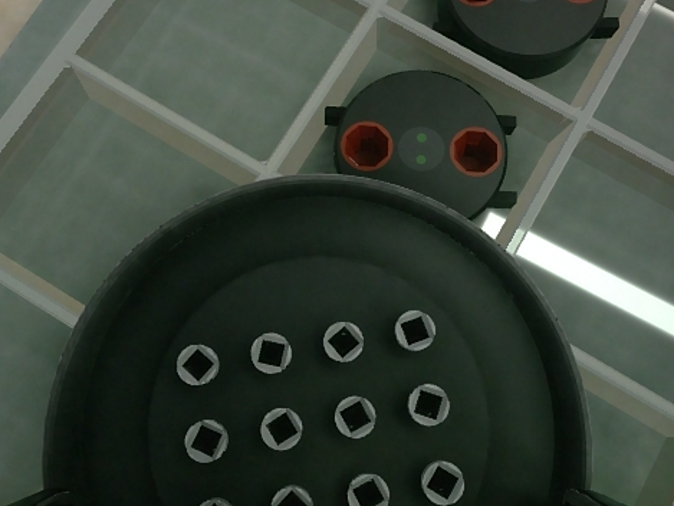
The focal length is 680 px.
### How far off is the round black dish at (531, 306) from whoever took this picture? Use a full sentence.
The estimated depth of the round black dish at (531, 306) from the camera is 146 millimetres.

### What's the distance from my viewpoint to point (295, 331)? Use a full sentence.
Point (295, 331) sits 143 millimetres from the camera.

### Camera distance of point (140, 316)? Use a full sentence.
The scene depth at point (140, 316) is 148 millimetres.

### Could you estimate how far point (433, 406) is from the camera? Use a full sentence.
Relative to the camera, point (433, 406) sits at a depth of 140 millimetres.

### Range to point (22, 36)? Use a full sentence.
Point (22, 36) has a depth from the camera of 196 millimetres.

